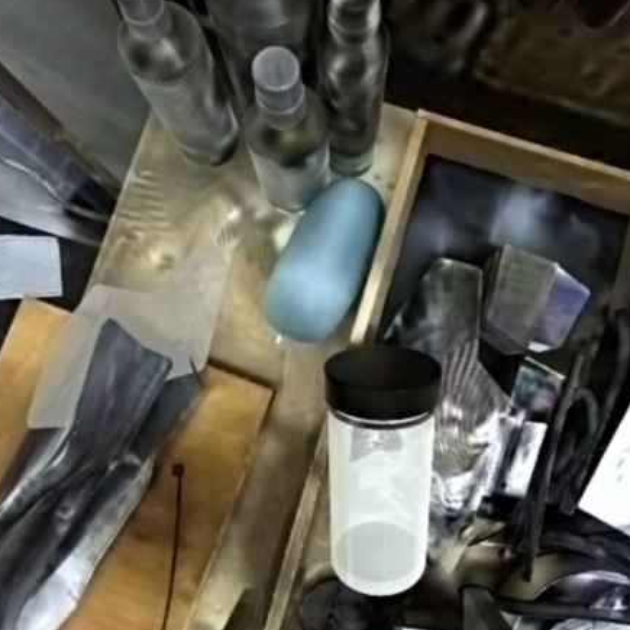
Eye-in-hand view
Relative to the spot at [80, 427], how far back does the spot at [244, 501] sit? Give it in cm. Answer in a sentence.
Along the optical axis, the spot at [244, 501] is offset behind the spot at [80, 427] by 4 cm.
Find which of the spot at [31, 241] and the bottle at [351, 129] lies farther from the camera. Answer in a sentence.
As for the spot at [31, 241] and the bottle at [351, 129], the farther away is the spot at [31, 241].
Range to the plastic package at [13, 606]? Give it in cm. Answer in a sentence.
From the lens, the plastic package at [13, 606] is about 24 cm away.
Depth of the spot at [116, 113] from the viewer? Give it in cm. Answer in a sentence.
The estimated depth of the spot at [116, 113] from the camera is 54 cm.
